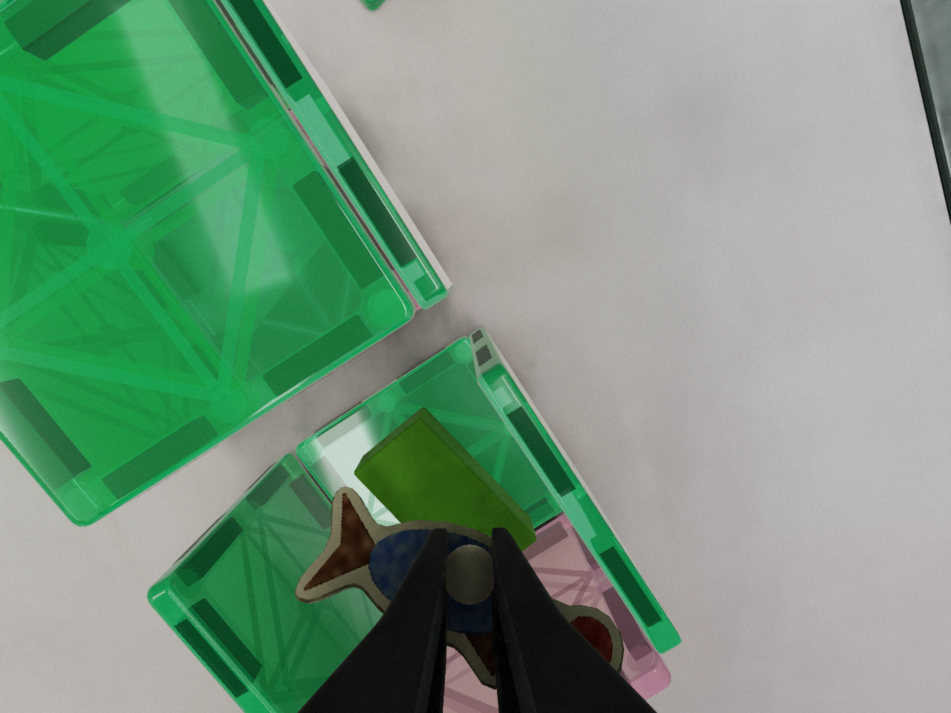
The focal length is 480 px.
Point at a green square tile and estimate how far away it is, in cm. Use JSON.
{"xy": [547, 454], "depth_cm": 9.5}
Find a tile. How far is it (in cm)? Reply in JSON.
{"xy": [336, 142], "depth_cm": 8.5}
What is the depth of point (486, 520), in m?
0.161
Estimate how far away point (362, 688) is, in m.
0.056
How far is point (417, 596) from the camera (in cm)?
7.5
